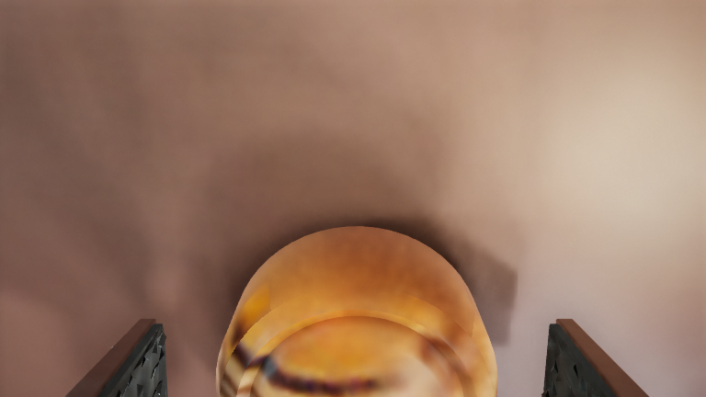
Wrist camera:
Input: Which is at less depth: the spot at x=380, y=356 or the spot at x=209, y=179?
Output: the spot at x=380, y=356
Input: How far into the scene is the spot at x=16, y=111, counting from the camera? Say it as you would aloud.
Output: one hundred fifty-eight millimetres
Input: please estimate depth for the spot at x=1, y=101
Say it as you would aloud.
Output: one hundred fifty-eight millimetres
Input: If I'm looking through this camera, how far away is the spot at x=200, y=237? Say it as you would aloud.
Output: one hundred sixty-eight millimetres
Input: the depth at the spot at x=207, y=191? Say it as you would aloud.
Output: one hundred sixty-four millimetres
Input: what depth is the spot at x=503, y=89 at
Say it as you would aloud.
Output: one hundred fifty-six millimetres
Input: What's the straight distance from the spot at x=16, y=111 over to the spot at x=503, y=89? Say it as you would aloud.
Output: one hundred twenty-four millimetres
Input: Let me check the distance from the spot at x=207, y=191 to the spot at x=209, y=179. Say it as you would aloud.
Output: three millimetres
